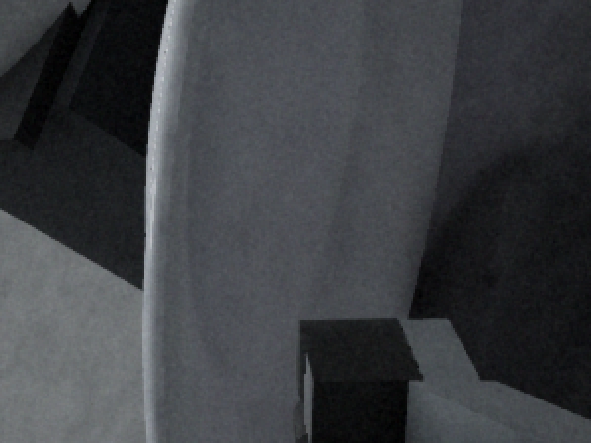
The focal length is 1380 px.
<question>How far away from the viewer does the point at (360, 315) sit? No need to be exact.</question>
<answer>29 cm.</answer>
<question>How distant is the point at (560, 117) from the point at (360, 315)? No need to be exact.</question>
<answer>6 cm.</answer>
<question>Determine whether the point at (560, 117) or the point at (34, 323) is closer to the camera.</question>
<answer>The point at (560, 117).</answer>
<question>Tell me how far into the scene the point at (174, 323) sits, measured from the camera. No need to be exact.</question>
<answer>19 cm.</answer>
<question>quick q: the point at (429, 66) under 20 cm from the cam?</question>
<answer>No.</answer>
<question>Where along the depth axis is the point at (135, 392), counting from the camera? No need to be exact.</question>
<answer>162 cm.</answer>
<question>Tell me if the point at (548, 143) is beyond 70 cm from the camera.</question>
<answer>No.</answer>
